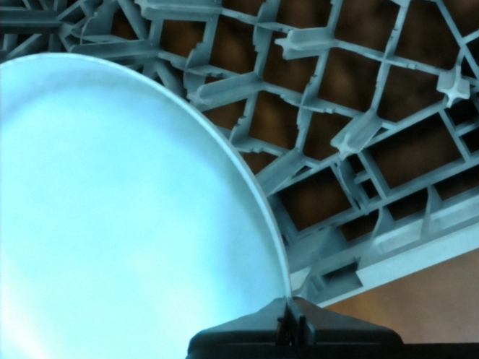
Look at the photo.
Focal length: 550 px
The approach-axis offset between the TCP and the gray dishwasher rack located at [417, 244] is 4.3 centimetres.
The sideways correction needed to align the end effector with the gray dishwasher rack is 5.7 centimetres right.
